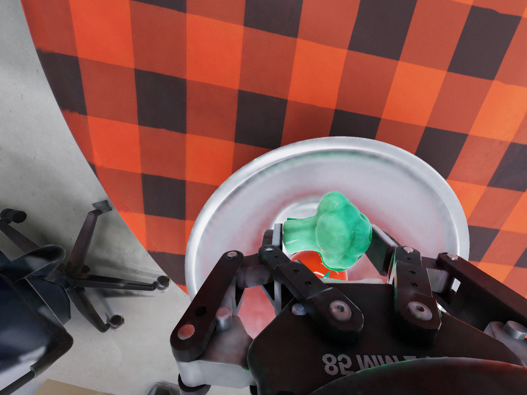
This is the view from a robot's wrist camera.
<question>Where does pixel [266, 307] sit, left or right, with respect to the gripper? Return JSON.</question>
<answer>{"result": "left"}</answer>
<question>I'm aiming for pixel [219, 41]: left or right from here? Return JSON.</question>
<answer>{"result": "left"}</answer>
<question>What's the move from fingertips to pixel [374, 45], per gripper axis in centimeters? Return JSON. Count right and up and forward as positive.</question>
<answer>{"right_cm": 3.8, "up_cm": 13.5, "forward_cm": 4.6}</answer>
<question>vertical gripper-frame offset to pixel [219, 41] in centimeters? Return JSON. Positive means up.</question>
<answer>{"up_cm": 13.6}</answer>
